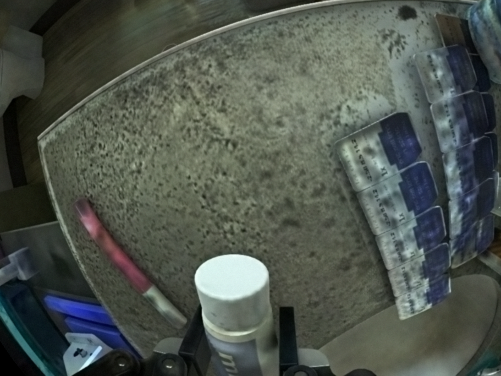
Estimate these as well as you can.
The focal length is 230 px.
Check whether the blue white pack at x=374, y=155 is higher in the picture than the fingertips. Yes.
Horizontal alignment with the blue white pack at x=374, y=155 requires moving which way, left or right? Right.
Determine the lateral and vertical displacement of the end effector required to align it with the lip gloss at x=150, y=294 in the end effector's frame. Left by 74 mm, down by 17 mm.
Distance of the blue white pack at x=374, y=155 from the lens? Approximately 110 mm.
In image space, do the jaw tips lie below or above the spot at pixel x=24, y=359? Above.
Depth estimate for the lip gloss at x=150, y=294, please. Approximately 125 mm.
